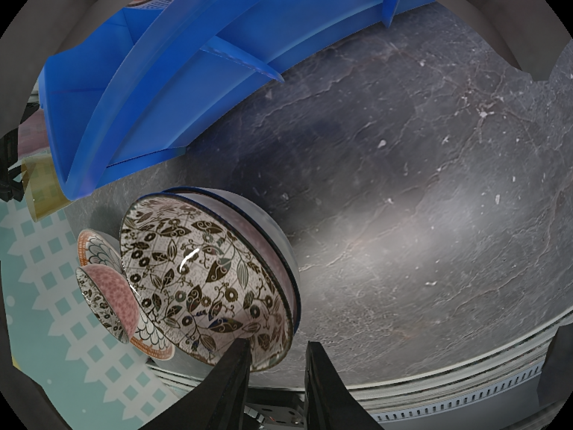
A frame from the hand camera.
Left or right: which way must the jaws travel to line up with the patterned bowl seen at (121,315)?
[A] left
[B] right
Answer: A
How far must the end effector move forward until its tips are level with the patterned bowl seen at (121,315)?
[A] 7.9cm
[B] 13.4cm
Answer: A
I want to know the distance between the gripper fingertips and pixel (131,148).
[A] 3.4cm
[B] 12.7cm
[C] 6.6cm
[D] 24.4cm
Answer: B
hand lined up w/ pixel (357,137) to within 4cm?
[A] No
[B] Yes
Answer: A
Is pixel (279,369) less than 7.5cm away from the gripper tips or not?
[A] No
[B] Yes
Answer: A
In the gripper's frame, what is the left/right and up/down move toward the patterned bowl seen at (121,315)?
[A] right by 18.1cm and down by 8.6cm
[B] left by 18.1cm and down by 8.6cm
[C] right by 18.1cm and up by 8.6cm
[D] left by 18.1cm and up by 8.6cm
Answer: B
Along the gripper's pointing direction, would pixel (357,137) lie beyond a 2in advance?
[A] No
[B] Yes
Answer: B
